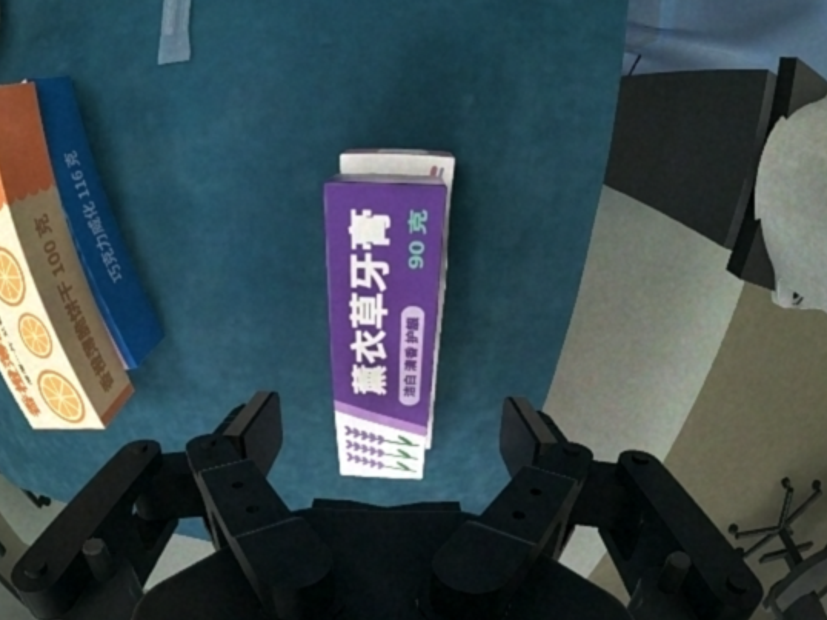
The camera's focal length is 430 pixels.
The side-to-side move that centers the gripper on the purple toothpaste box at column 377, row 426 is 1.0 cm left.
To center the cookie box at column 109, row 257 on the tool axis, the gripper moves 19.4 cm left and 5.9 cm up.
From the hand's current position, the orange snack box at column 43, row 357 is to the left.
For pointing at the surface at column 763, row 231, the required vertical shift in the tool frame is up.
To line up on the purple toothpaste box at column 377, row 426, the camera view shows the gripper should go down.
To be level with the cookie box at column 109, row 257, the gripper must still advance 11.1 cm.
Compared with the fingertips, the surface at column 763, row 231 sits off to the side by 25.4 cm right.
